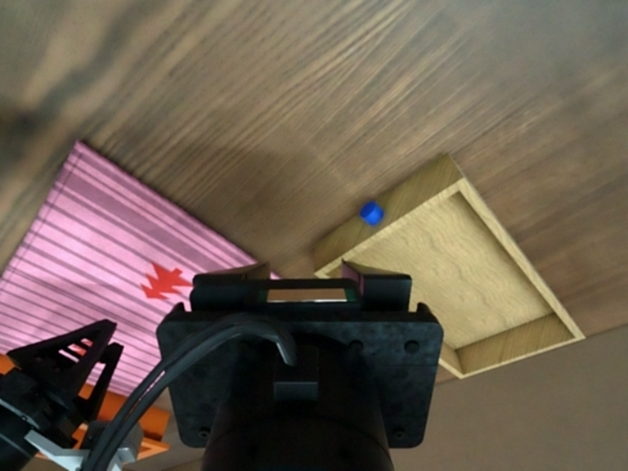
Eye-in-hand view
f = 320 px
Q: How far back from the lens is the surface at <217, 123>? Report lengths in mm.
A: 263 mm.
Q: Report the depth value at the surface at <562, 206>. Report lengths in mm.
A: 308 mm.
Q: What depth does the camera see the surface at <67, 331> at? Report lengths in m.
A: 0.468 m.
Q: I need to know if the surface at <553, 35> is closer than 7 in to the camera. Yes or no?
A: No.
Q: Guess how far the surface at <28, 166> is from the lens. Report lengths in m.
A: 0.294 m.
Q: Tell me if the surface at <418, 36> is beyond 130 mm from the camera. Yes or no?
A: Yes.
